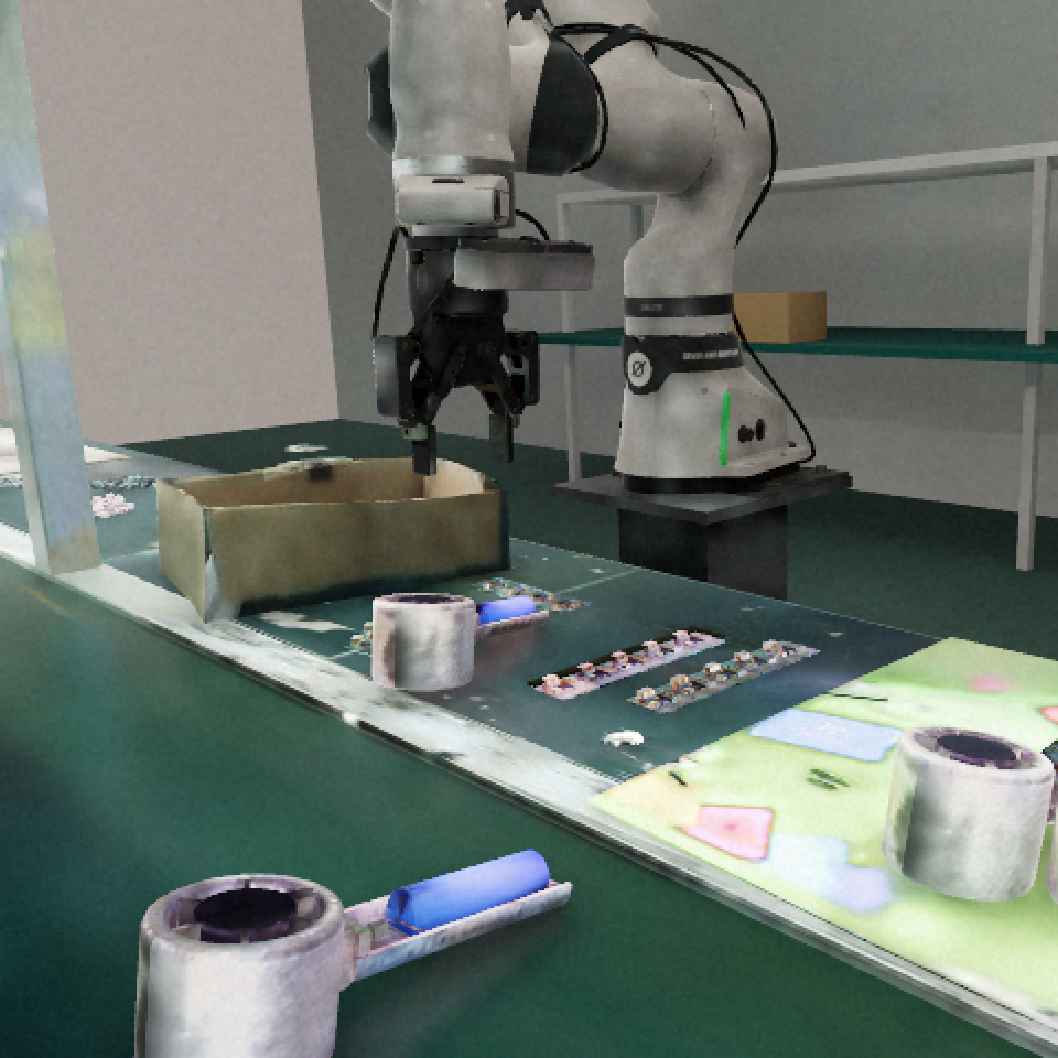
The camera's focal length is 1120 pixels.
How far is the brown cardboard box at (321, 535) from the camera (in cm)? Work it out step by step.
Actual size ≈ 29.5 cm
Opposite edges: (159, 552), (508, 517)
Size in pixels = √((508 − 159)² + (552 − 517)²) = 351 px
Distance = focal length × actual size ÷ size in pixels = 1120 × 29.5 ÷ 351 = 94.1 cm
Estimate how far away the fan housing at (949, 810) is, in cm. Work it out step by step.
Actual size ≈ 5.8 cm
Opposite edges: (888, 800), (1044, 826)
Size in pixels = √((1044 − 888)² + (826 − 800)²) = 158 px
Distance = focal length × actual size ÷ size in pixels = 1120 × 5.8 ÷ 158 = 41.1 cm
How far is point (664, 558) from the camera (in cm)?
120.0
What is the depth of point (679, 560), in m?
1.184
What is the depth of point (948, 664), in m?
0.691
